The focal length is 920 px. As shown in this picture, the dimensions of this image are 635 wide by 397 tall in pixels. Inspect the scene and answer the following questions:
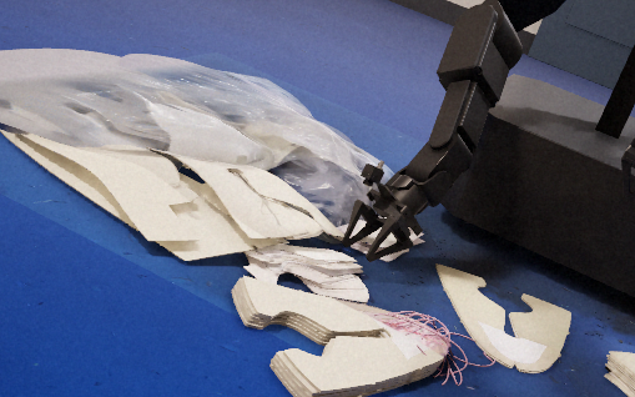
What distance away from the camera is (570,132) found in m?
1.81

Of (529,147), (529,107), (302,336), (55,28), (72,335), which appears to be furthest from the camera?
(55,28)

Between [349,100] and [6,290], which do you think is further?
[349,100]

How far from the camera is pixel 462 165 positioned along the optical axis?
61.44 inches

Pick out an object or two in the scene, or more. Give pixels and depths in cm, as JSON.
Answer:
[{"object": "white plastic bag", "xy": [130, 105], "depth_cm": 169.8}]

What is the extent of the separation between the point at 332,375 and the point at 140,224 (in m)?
0.39

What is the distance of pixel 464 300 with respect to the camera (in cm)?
154.0

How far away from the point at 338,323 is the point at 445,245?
1.734 ft

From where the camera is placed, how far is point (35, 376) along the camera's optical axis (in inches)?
39.14

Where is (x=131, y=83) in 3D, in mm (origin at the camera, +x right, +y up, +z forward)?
(-371, 231, 1837)

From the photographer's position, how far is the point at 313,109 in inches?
91.40

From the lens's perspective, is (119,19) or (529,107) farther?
(119,19)

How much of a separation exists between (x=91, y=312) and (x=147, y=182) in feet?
1.13

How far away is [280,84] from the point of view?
95.89 inches

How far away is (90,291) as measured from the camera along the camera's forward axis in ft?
3.90

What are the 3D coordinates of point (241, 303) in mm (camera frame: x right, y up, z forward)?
(-105, -145, 1267)

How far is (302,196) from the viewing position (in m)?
1.63

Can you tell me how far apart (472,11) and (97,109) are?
70.0 centimetres
